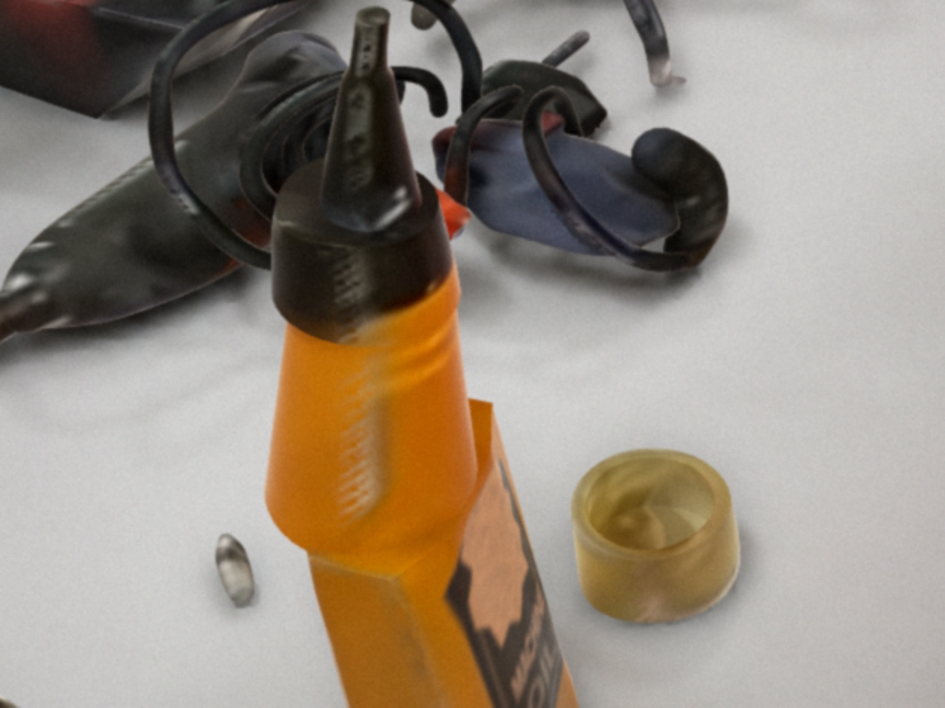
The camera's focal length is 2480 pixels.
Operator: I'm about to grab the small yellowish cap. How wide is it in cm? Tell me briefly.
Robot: Best guess: 3.1 centimeters.
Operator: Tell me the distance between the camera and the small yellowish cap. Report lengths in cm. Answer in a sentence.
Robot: It's about 45.7 centimeters away.
